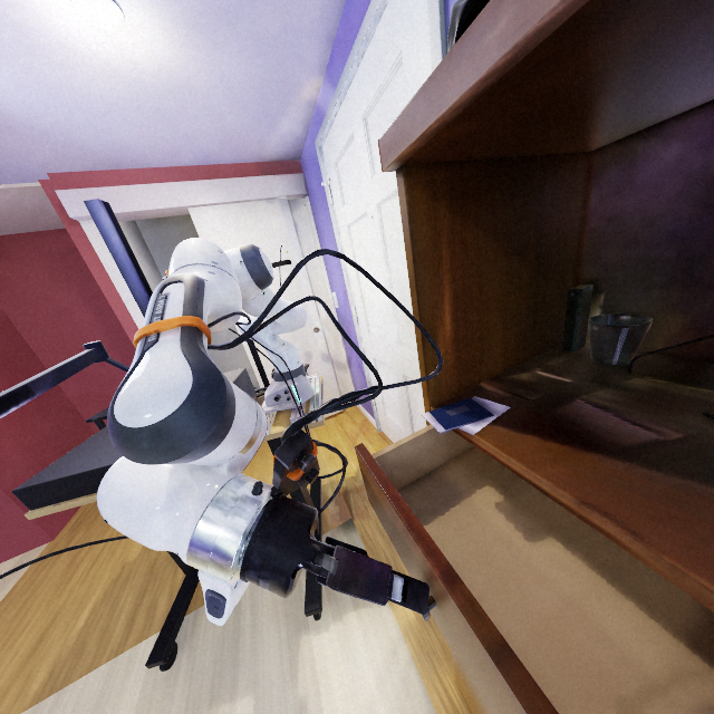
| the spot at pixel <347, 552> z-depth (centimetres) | 19.5 |
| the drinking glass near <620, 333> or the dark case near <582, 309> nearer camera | drinking glass |
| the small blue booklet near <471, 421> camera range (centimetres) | 33.9 |
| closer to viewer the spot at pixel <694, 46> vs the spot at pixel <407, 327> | spot at pixel <694, 46> |
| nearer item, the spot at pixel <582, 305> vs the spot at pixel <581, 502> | spot at pixel <581, 502> |
